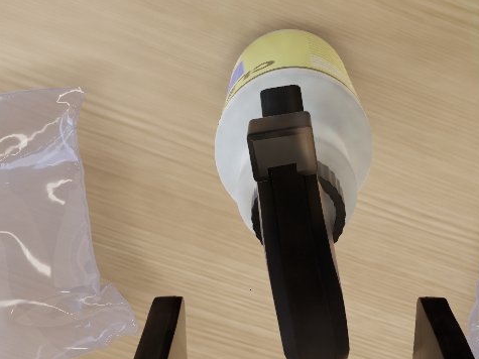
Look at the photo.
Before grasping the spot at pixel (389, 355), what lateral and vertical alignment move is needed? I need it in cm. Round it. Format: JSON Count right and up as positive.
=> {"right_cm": 7, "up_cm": -19}
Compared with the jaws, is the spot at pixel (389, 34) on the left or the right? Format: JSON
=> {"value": "right"}
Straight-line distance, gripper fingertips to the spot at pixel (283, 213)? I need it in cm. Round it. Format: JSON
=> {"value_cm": 3}
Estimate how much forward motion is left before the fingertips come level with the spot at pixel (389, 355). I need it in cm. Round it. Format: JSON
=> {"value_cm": 26}
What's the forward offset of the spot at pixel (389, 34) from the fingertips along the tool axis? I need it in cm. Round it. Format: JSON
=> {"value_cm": 26}
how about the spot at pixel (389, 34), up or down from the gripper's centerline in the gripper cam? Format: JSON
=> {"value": "up"}
